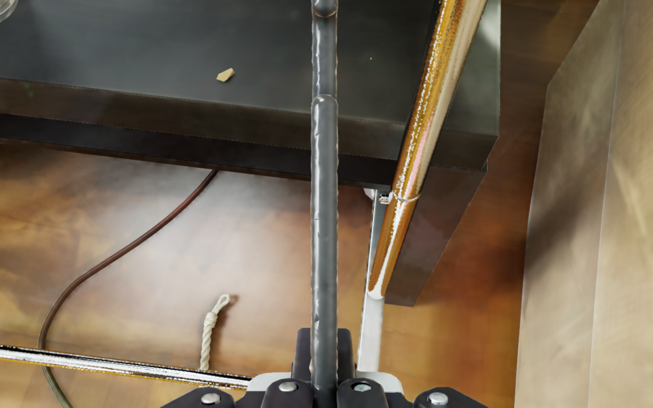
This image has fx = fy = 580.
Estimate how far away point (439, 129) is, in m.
0.355
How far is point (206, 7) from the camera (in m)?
0.446
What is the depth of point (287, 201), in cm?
87.7
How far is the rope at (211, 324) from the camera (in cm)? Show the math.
True size ≈ 9.4 cm
Edges: (200, 363), (221, 295)
Apparent size = √((221 − 200)² + (363 − 295)²) = 71 px
Distance = focal length × true size ÷ apparent size = 580 × 9.4 ÷ 71 = 76.8 cm
